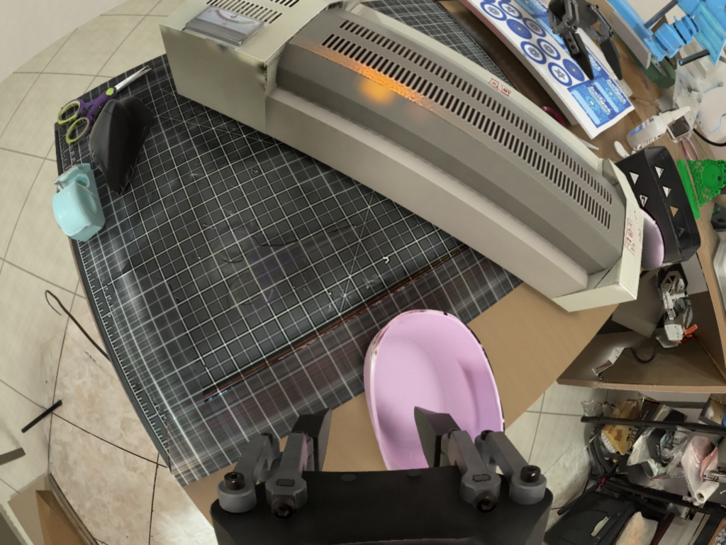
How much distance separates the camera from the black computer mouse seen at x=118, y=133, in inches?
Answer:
9.3in, roughly.
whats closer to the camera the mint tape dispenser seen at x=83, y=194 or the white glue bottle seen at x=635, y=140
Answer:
The closer one is the mint tape dispenser.
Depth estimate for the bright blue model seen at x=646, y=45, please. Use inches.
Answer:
Estimated at 13.7in.
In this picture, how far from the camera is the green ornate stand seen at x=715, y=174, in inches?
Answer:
It's about 16.0in away.
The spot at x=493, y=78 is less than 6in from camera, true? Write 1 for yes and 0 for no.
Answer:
0
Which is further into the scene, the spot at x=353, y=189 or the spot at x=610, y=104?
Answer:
Probably the spot at x=610, y=104.
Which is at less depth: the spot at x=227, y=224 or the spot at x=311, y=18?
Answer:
The spot at x=311, y=18, by the look of it.
